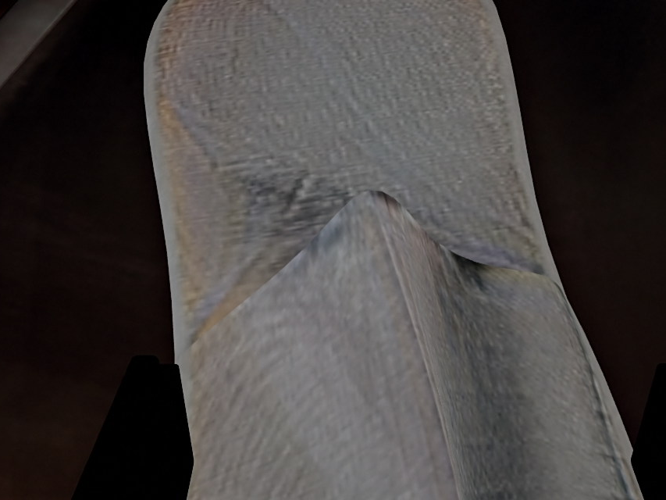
Of the spot at pixel (380, 348) and the spot at pixel (594, 208), the more remote from the camera is the spot at pixel (594, 208).
The spot at pixel (201, 76) has a depth from the camera of 26.1 centimeters.
The direct distance between the spot at pixel (223, 158) and the spot at pixel (287, 62) works out to 4.4 centimeters.
The camera is separated from the spot at pixel (287, 62) by 26.2 centimeters.
The depth of the spot at pixel (253, 7) is 27.9 centimeters.
From the viewpoint of this photo, the spot at pixel (223, 158) is 24.0 centimeters away.
The range from the camera to the spot at pixel (184, 339) is 20.6 centimeters.
